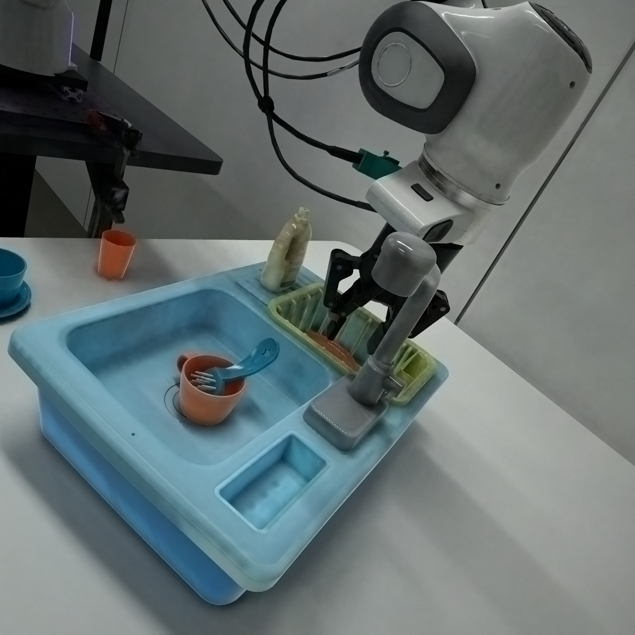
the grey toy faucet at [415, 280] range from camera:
29.4 centimeters
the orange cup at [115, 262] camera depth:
64.5 centimeters
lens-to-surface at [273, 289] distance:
58.4 centimeters
